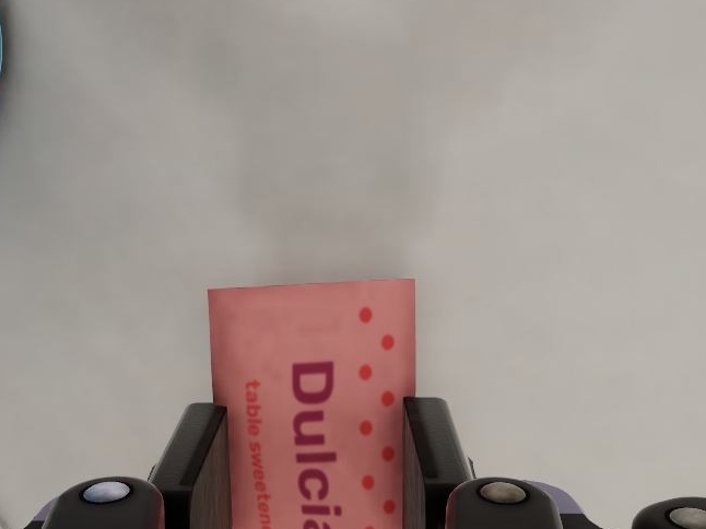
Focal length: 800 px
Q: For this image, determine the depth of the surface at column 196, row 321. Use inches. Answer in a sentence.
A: Seen from the camera, the surface at column 196, row 321 lies at a depth of 7.2 inches.
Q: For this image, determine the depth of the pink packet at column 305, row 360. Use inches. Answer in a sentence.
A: Seen from the camera, the pink packet at column 305, row 360 lies at a depth of 4.9 inches.
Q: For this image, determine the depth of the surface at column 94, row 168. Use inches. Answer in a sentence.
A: Seen from the camera, the surface at column 94, row 168 lies at a depth of 7.0 inches.
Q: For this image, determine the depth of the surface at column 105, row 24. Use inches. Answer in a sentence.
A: Seen from the camera, the surface at column 105, row 24 lies at a depth of 6.8 inches.
